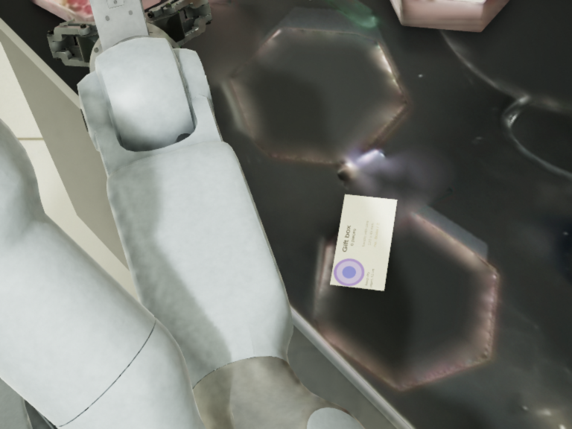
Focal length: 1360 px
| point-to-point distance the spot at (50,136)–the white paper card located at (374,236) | 75.9 centimeters |
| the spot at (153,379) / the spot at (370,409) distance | 64.5 centimeters |
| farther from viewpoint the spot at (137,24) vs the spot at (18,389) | The spot at (137,24) |
